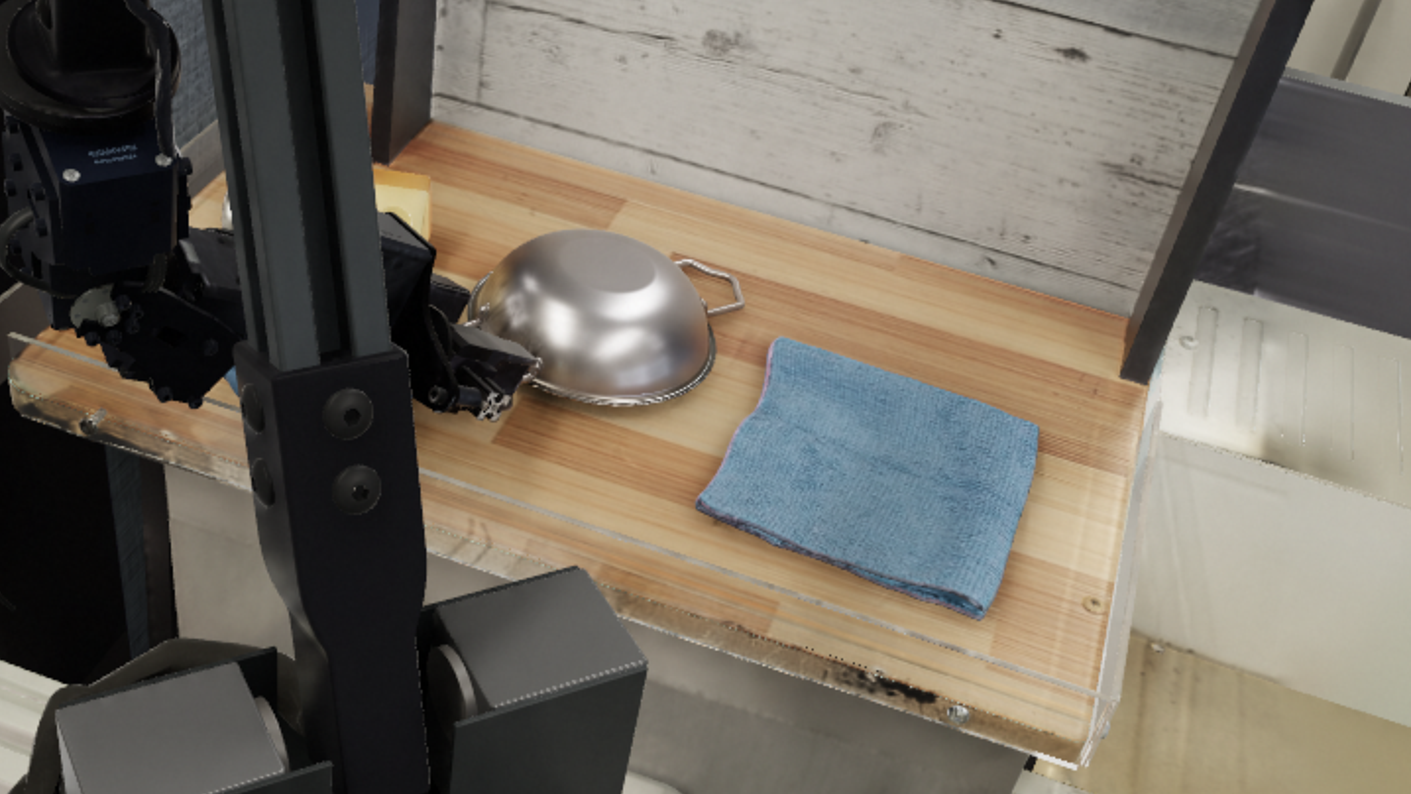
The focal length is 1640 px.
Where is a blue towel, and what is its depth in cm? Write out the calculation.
Location: (796, 460)
Edge pixels: (742, 422), (1017, 526)
Size in pixels = sqrt((1017 - 742)**2 + (526 - 422)**2) = 294 px
Physical size ~ 10.2 cm
Distance = focal length * physical size / size in pixels = 1640 * 10.2 / 294 = 56.9 cm
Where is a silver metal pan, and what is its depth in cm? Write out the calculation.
Location: (610, 307)
Edge pixels: (479, 279), (715, 357)
Size in pixels = sqrt((715 - 479)**2 + (357 - 279)**2) = 249 px
Physical size ~ 9.4 cm
Distance = focal length * physical size / size in pixels = 1640 * 9.4 / 249 = 61.9 cm
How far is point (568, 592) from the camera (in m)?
0.332
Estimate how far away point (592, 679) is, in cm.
31.5
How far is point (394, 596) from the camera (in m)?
0.294
